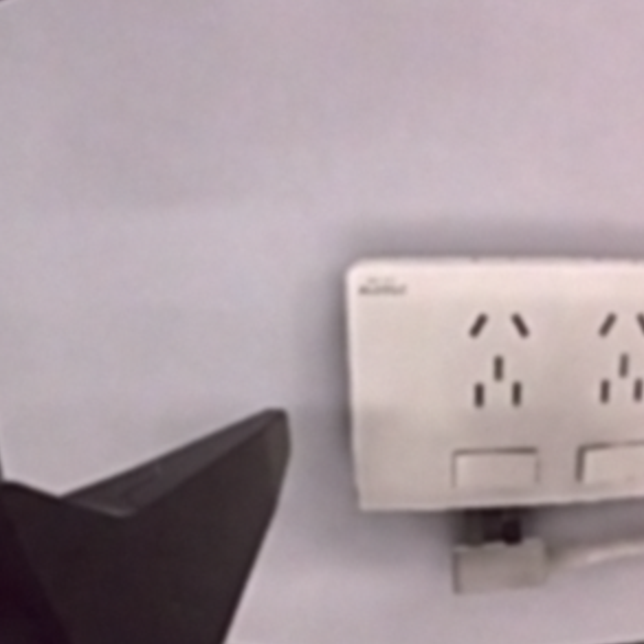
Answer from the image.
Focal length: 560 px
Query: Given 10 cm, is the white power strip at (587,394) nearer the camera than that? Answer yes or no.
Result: No
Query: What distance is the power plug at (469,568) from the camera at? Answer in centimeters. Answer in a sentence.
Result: The range from the camera to the power plug at (469,568) is 17.6 cm.
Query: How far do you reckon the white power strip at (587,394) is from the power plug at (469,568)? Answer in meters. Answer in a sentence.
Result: The distance from the white power strip at (587,394) to the power plug at (469,568) is 0.074 m.
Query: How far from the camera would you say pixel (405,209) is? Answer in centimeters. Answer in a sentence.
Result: From the lens, pixel (405,209) is about 19.2 cm away.
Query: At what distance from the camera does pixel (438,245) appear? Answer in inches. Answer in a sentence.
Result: Pixel (438,245) sits 7.6 in from the camera.
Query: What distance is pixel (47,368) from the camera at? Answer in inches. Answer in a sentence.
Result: The estimated depth of pixel (47,368) from the camera is 8.8 in.
